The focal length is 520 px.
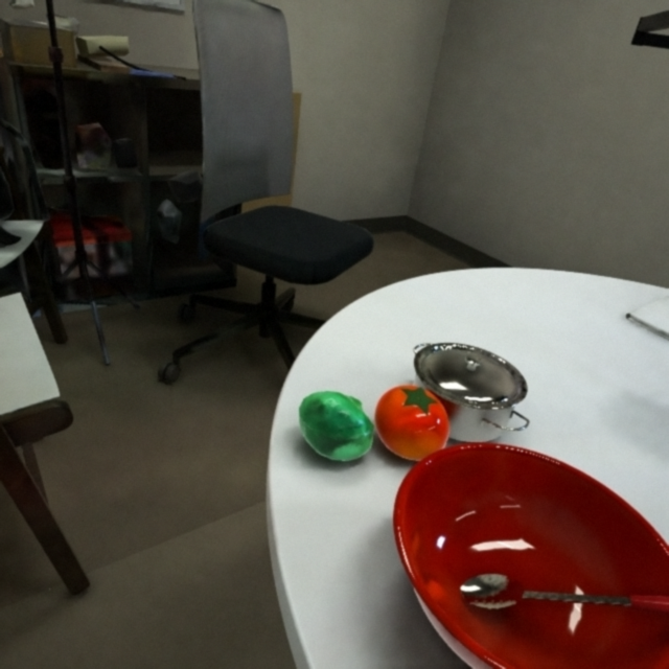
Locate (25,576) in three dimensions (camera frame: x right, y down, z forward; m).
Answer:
(-0.621, 0.487, 1.046)

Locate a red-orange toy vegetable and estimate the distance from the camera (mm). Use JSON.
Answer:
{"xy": [398, 425], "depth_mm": 397}

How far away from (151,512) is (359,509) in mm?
1008

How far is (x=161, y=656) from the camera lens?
0.949 meters

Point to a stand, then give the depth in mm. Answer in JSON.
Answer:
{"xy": [79, 253], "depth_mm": 1672}

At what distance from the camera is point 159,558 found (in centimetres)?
111.8

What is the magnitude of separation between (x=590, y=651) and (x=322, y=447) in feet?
0.662

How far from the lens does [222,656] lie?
0.962 metres

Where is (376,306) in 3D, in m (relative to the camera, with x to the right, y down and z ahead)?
(0.052, -0.034, 0.642)

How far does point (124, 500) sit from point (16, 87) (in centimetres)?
124.7

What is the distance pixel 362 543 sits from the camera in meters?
0.339

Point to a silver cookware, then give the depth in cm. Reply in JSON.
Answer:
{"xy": [459, 377], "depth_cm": 44.1}

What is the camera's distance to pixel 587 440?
1.527ft

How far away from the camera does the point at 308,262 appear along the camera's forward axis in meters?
1.429

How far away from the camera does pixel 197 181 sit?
1866mm

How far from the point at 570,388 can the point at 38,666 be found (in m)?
0.997

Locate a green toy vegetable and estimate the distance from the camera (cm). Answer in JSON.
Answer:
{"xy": [324, 422], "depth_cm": 38.0}

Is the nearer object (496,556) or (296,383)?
(496,556)

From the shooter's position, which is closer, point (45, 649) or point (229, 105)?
point (45, 649)

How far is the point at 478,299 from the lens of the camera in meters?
0.702

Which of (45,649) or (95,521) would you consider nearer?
(45,649)

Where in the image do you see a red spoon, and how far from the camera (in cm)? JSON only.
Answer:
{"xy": [482, 596], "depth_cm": 30.7}
